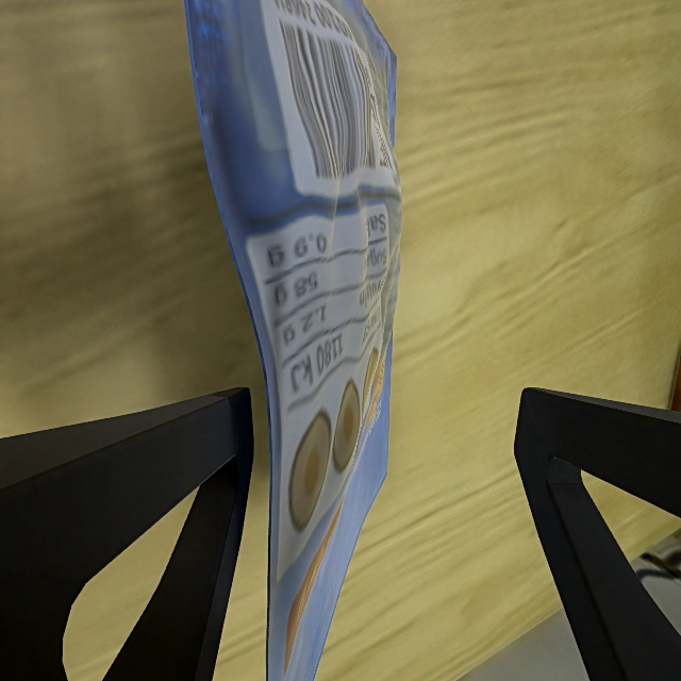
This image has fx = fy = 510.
Question: Could you tell me how far apart the blue food package at 278,184 and the surface at 380,330 really are? Measure in centimeters.
Answer: 6.5

Question: Length of the straight line joining the surface at 19,553 and the surface at 381,333? Measure in centimeters.
Answer: 10.0

Question: From this vantage point, how far off is the blue food package at 278,184? Measure in centimeters.
Answer: 6.5

Question: Going by depth from the camera, is the surface at 317,295 the nearer one relative to the surface at 19,553? Return a boolean.
Answer: False

Question: Based on this photo, what's the distance between the surface at 317,295 and the surface at 305,559? Measure in centimeters.
Answer: 4.9

